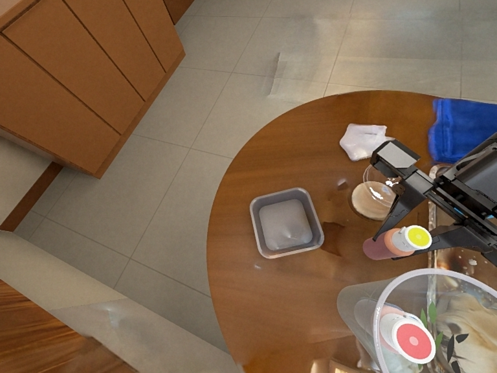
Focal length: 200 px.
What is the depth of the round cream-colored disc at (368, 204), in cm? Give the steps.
Real size: about 3.7 cm
Opposite edges: (360, 214), (374, 198)
Size in the image = sqrt((374 - 360)^2 + (214 - 198)^2) = 21 px
Distance = focal length * real size / size in the image = 200 * 3.7 / 21 = 35.2 cm
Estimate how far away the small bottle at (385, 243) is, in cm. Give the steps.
Real size: about 2.9 cm
Opposite edges: (381, 233), (391, 257)
Size in the image = sqrt((391 - 381)^2 + (257 - 233)^2) = 26 px
Distance = focal length * real size / size in the image = 200 * 2.9 / 26 = 22.3 cm
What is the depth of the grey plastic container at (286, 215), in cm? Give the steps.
Real size: about 10.5 cm
Opposite edges: (254, 231), (317, 215)
Size in the image = sqrt((317 - 254)^2 + (231 - 215)^2) = 65 px
Distance = focal length * real size / size in the image = 200 * 10.5 / 65 = 32.3 cm
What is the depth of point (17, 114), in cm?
96.3
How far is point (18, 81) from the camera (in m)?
0.938
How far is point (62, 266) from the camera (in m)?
1.143
